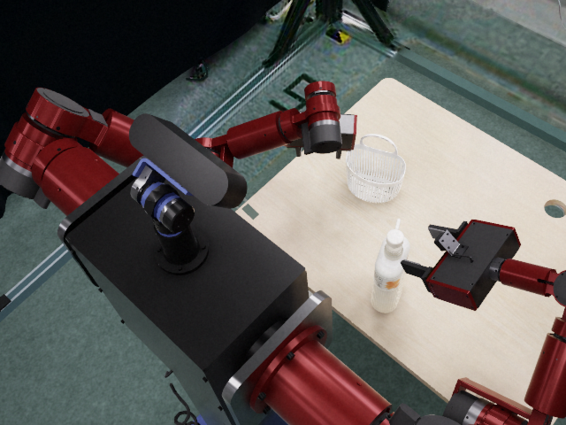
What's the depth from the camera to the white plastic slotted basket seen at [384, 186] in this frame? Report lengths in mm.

1448 mm

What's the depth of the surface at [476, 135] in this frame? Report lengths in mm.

1613 mm

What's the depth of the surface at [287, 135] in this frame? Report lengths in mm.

1191 mm

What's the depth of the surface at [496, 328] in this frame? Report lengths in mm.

1344 mm

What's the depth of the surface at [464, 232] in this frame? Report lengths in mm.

1117 mm

